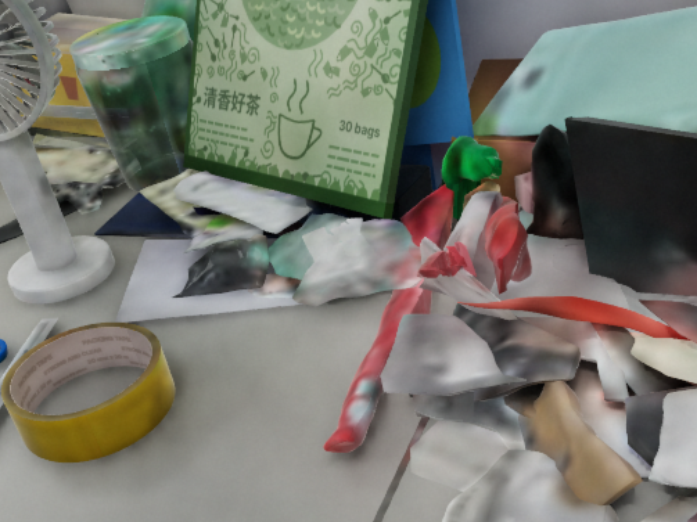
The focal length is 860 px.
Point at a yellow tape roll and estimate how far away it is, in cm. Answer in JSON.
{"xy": [49, 374], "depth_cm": 49.9}
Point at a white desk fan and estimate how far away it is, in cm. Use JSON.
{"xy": [45, 279], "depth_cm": 58.6}
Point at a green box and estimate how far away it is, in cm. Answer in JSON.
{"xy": [329, 118], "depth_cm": 55.9}
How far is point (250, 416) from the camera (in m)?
0.466
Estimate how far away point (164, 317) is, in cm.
54.7
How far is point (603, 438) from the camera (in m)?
0.400
